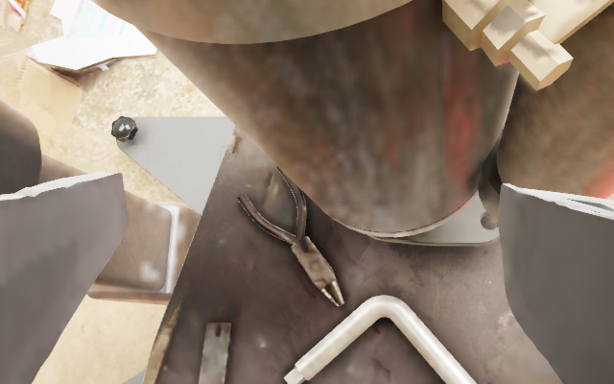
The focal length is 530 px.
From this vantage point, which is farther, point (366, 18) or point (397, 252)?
point (397, 252)

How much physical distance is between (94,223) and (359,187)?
0.513ft

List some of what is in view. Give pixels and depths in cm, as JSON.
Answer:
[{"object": "flat grey metal strip", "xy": [218, 348], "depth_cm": 45.0}, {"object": "dark pliers", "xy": [318, 276], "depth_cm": 43.9}]

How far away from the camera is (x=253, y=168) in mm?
488

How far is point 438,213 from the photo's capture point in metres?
0.292

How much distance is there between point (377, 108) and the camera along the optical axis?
0.142 meters

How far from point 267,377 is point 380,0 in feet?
1.297

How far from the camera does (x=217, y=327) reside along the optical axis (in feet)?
1.490

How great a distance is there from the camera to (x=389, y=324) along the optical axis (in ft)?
1.399

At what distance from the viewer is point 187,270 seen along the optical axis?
0.478m

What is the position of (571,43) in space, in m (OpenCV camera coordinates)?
(0.060, -0.034, 0.120)

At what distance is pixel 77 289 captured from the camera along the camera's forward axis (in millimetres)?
65

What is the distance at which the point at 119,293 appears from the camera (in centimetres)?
62.2

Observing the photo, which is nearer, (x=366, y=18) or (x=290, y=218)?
(x=366, y=18)

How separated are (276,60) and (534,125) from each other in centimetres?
9.8

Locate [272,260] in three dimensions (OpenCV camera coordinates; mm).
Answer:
(-30, 60, 462)

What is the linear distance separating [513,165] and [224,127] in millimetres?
1125
